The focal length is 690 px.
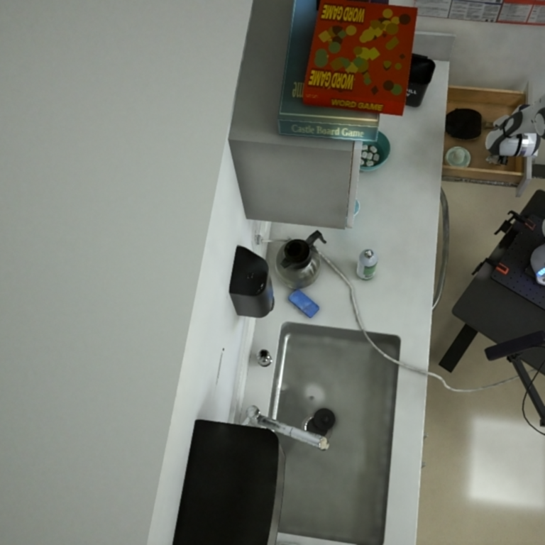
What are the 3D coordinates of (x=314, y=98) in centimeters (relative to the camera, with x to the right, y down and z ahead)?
(9.6, -39.7, 157.5)

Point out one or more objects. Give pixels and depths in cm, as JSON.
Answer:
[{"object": "steel carafe", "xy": [292, 270], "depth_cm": 240.2}, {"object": "black ping pong paddle", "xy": [467, 125], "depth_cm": 288.0}, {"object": "red game box", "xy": [375, 76], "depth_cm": 156.1}, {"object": "teal bowl", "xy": [384, 155], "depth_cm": 266.6}]

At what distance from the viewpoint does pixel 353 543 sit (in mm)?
2313

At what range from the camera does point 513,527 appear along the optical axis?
2980 millimetres

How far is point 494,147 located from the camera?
246.7 centimetres

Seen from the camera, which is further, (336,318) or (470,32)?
(470,32)

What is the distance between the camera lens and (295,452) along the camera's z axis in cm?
244.7

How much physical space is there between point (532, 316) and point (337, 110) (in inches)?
49.34

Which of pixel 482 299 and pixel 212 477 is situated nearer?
pixel 212 477

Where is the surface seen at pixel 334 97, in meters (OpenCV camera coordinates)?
(0.140, -0.395, 1.559)

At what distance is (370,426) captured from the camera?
2.46m

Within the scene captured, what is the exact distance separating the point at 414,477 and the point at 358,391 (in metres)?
0.38

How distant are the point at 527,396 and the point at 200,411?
199.3 centimetres

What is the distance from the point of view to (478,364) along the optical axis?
3238 millimetres

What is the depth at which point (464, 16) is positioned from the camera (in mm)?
2575

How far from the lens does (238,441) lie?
1.63 metres

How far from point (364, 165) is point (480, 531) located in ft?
5.43

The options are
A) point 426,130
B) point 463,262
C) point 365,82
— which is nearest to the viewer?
point 365,82
